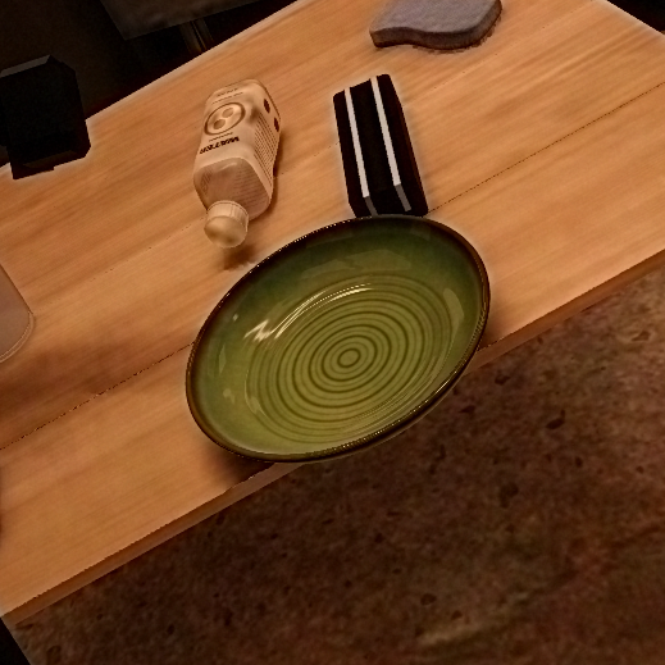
Need to know the nearer one: the white plastic bottle at 227,172 or the spot at pixel 96,219.
white plastic bottle at 227,172
The blue sponge at 449,8 further away than the navy blue striped block at 392,174?
Yes.
Estimate the camera's range to the spot at pixel 65,541. Use millimetres.
571
